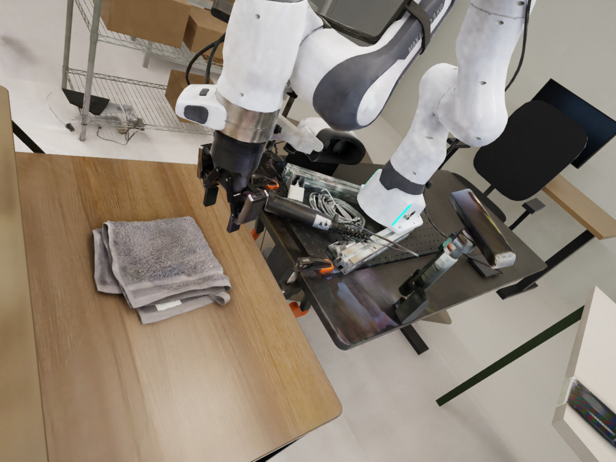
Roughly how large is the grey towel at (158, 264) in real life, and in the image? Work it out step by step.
Real size ≈ 19.5 cm
Endpoints: (94, 280), (212, 251)
Apparent size = √((212 − 94)² + (280 − 251)²) = 122 px
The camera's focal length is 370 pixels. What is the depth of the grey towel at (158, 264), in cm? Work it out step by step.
Distance = focal length × real size / apparent size = 370 × 19.5 / 122 = 59.1 cm
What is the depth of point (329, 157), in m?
1.035
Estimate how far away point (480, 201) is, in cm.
168.1
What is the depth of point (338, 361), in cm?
158.0
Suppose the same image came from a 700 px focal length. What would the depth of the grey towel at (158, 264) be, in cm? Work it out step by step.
Distance = focal length × real size / apparent size = 700 × 19.5 / 122 = 111.9 cm
